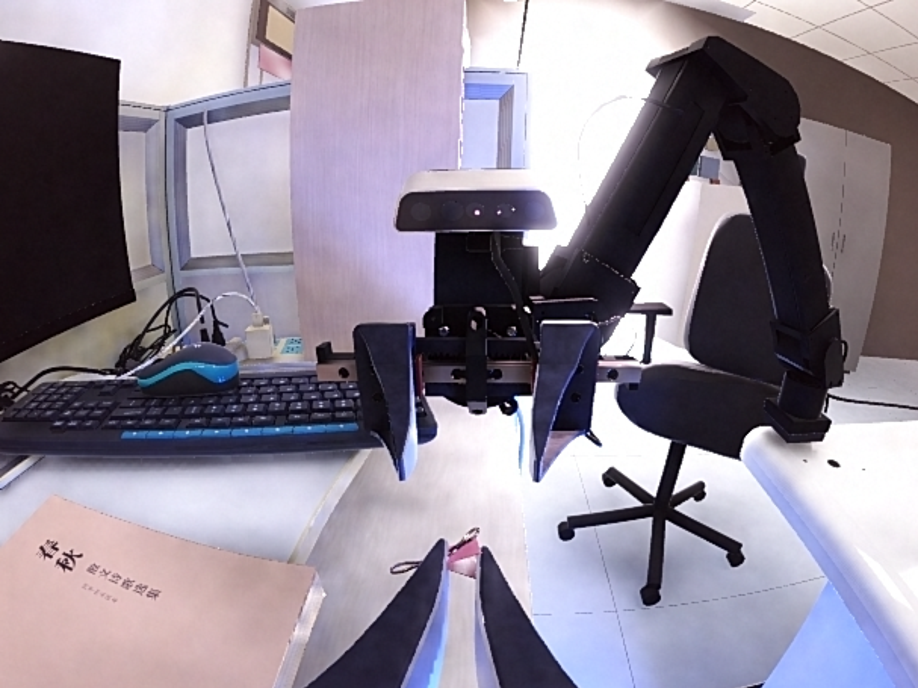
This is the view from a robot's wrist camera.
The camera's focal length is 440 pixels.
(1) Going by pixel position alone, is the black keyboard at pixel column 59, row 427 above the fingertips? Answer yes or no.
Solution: Yes.
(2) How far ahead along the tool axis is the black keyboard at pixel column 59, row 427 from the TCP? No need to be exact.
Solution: Estimated 14 cm.
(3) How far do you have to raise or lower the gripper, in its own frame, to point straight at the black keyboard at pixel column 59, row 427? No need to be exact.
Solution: Shift 6 cm down.
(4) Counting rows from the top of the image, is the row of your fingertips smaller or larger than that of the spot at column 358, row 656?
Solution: The row number is smaller for the fingertips.
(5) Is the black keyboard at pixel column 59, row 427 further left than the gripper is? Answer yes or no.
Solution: yes
